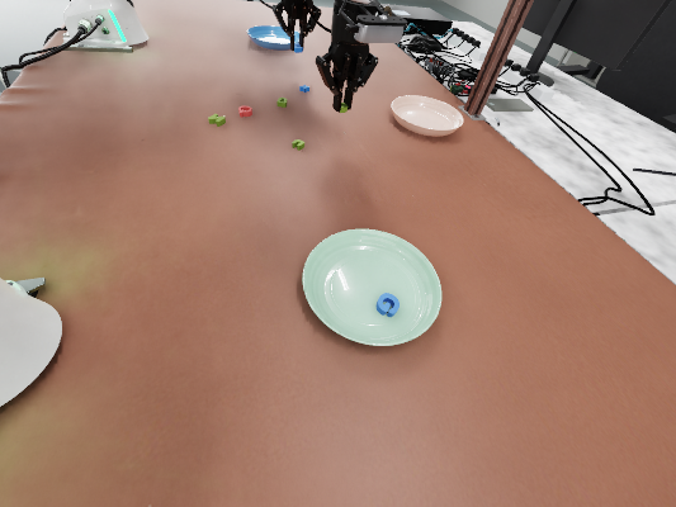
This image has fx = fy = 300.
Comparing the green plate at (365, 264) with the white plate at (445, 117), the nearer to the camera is the green plate.
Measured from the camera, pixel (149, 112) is 71.5 cm away.
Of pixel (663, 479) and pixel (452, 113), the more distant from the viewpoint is pixel (452, 113).
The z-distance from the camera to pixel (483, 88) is 84.1 cm.
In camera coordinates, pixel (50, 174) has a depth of 54.4 cm.
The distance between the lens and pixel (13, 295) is 31.9 cm.
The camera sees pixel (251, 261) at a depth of 46.7 cm.
